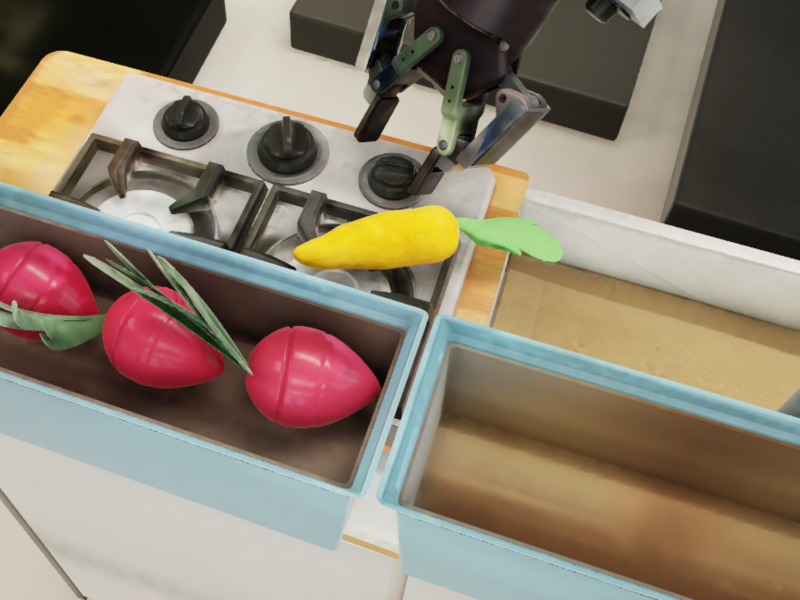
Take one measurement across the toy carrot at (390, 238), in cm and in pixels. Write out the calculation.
True span ≈ 16.5 cm
Edge pixels: (305, 242), (546, 231)
Span in the image = √((546 − 305)² + (242 − 231)²) = 241 px
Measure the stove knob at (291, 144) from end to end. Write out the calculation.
True span ≈ 4.3 cm
Edge pixels: (267, 169), (307, 129)
Span in the image = √((307 − 267)² + (169 − 129)²) = 57 px
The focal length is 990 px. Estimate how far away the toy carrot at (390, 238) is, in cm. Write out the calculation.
Depth = focal length × true span ÷ span in the image = 990 × 16.5 ÷ 241 = 67.8 cm
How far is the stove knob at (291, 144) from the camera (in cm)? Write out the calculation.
Depth = focal length × true span ÷ span in the image = 990 × 4.3 ÷ 57 = 74.7 cm
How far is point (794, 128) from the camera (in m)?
1.37
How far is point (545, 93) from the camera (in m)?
1.46
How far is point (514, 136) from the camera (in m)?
0.62
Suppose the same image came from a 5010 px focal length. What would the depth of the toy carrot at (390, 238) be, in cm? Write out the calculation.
Depth = focal length × true span ÷ span in the image = 5010 × 16.5 ÷ 241 = 343.0 cm
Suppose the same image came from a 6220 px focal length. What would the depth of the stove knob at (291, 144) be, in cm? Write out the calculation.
Depth = focal length × true span ÷ span in the image = 6220 × 4.3 ÷ 57 = 469.2 cm
